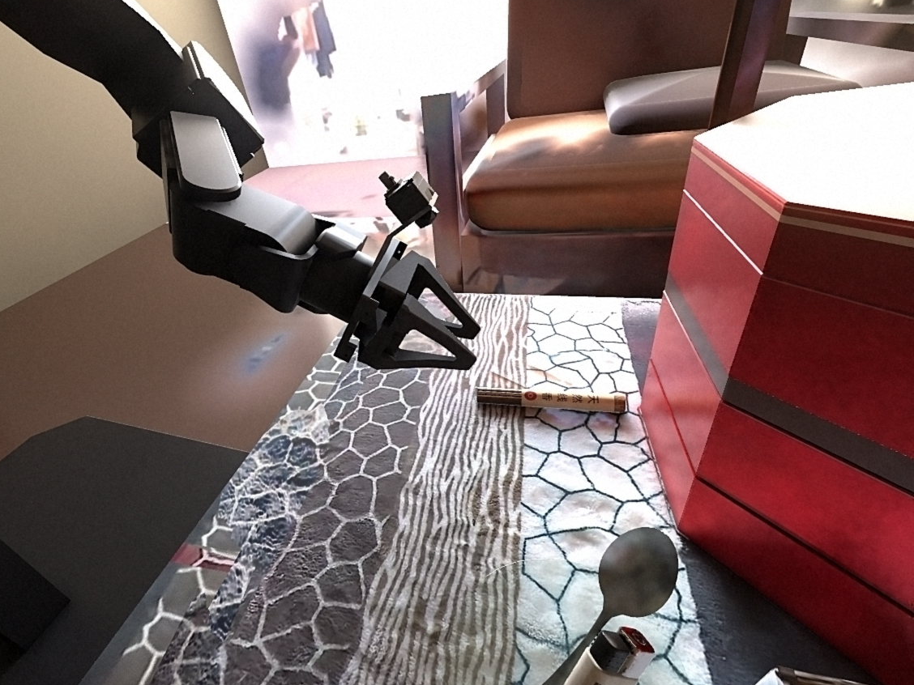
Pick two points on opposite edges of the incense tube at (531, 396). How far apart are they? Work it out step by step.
Physical span ≈ 11.7 cm
Edge pixels: (474, 393), (620, 403)
Span in pixels = sqrt((620 - 474)^2 + (403 - 393)^2) = 146 px
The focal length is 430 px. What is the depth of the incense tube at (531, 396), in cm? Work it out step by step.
Depth = focal length * physical span / span in pixels = 430 * 11.7 / 146 = 34.5 cm
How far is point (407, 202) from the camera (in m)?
0.29
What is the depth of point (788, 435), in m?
0.19
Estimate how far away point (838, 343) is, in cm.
16.5
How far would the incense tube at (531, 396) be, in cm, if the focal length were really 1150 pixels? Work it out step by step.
Depth = focal length * physical span / span in pixels = 1150 * 11.7 / 146 = 92.2 cm
